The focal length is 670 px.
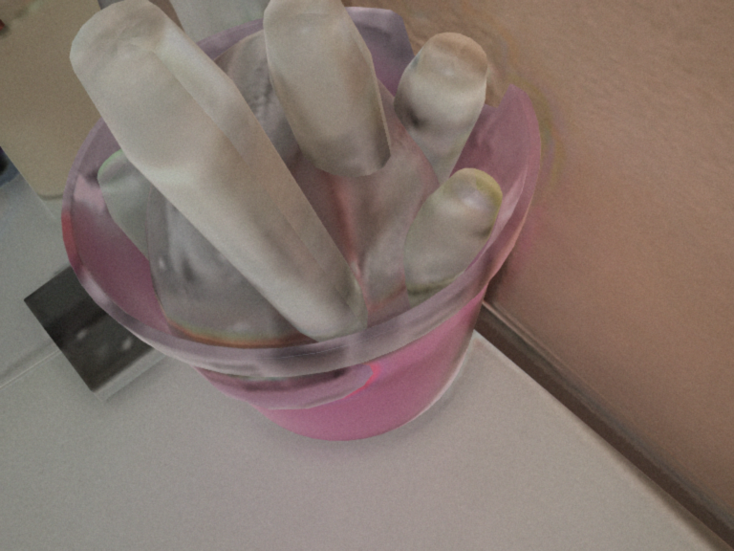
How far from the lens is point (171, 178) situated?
0.10m

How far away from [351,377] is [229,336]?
0.04 m

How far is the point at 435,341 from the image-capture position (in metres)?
0.19

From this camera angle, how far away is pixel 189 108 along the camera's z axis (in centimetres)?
9.1

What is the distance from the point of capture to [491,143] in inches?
8.32

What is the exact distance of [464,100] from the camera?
6.80 inches

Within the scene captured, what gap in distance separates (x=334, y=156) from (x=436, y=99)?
36 mm

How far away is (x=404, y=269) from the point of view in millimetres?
172

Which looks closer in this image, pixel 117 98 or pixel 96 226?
pixel 117 98

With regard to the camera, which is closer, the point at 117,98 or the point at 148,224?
the point at 117,98

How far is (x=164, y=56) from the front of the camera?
8.6cm

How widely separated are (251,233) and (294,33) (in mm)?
41

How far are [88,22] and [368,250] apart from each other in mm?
87

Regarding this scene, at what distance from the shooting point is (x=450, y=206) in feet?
0.50

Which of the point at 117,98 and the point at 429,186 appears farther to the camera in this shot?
the point at 429,186

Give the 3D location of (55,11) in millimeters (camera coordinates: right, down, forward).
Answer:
(-126, -107, 272)

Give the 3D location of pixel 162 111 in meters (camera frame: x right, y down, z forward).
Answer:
(-0.027, -0.022, 0.089)
